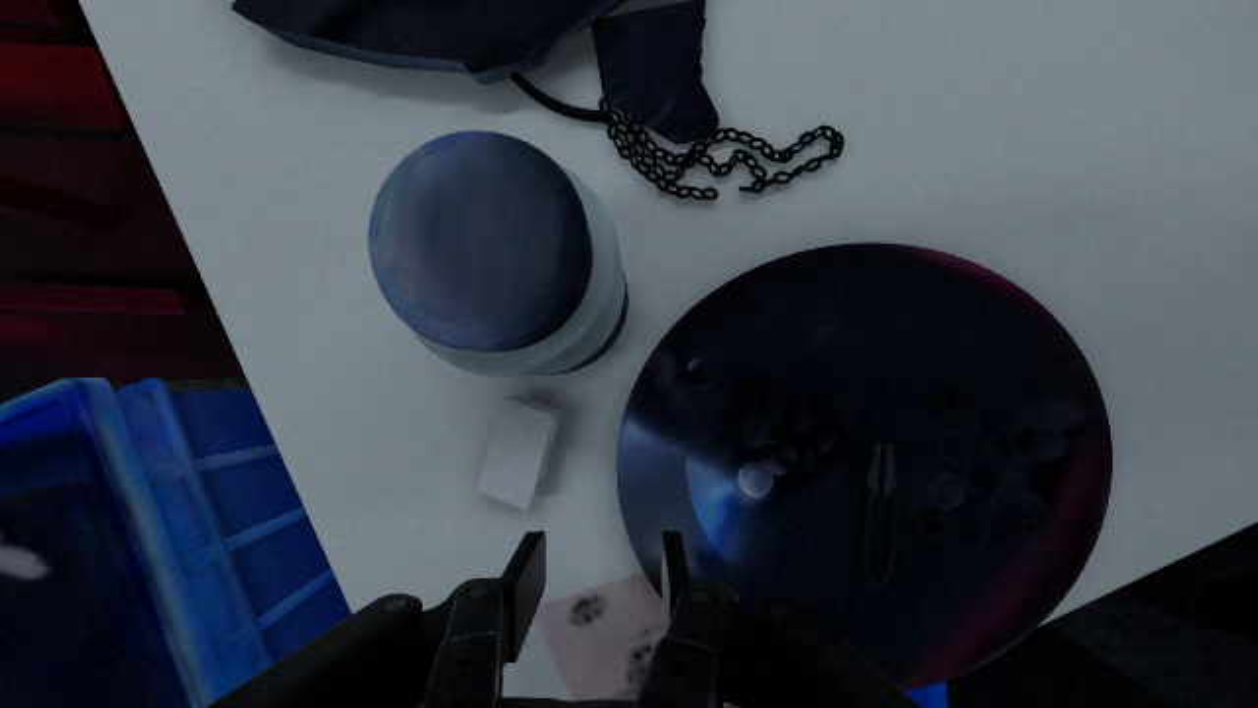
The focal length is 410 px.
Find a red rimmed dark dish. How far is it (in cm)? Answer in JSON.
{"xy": [818, 297], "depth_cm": 22.6}
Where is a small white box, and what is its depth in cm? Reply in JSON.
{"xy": [525, 417], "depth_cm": 21.3}
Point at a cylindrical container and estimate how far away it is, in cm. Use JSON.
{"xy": [484, 201], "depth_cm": 11.5}
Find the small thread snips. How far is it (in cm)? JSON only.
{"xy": [893, 504], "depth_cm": 21.8}
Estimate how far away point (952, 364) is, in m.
0.225
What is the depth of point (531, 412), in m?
0.213
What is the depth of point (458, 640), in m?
0.083
